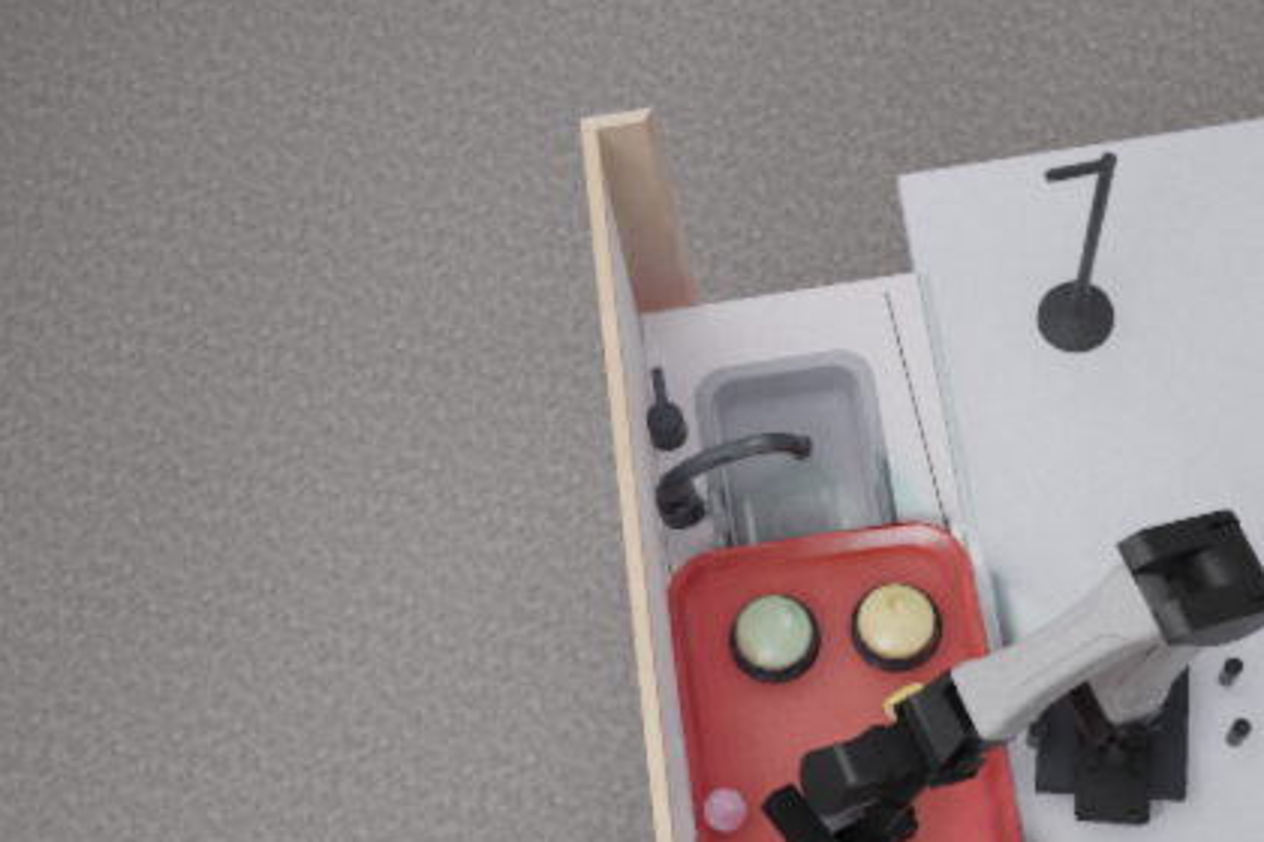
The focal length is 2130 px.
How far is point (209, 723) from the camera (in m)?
2.872
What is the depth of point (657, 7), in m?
3.170
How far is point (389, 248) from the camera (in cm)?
307.4
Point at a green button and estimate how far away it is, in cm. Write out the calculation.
Position in the image: (780, 629)
Opposite edges: (729, 640), (820, 640)
Size in pixels = 820 - 729 = 91 px
True size ≈ 8.8 cm
Distance from the camera = focal length * true size / size in pixels = 2130 * 8.8 / 91 = 206.0 cm
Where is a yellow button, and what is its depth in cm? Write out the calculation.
Position in the image: (907, 614)
Opposite edges: (849, 628), (941, 628)
Size in pixels = 941 - 849 = 92 px
True size ≈ 9.1 cm
Distance from the camera = focal length * true size / size in pixels = 2130 * 9.1 / 92 = 210.7 cm
